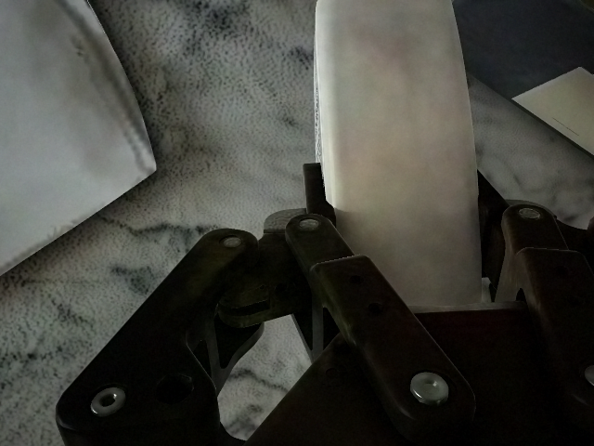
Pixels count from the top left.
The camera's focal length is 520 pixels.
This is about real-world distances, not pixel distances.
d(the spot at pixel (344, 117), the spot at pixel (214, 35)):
19.5 centimeters
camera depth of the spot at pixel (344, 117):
13.8 centimeters
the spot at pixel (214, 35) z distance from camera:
30.4 centimeters
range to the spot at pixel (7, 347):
31.1 centimeters
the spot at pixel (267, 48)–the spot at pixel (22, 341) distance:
22.8 centimeters
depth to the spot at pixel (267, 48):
30.5 centimeters
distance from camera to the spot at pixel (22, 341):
31.1 centimeters
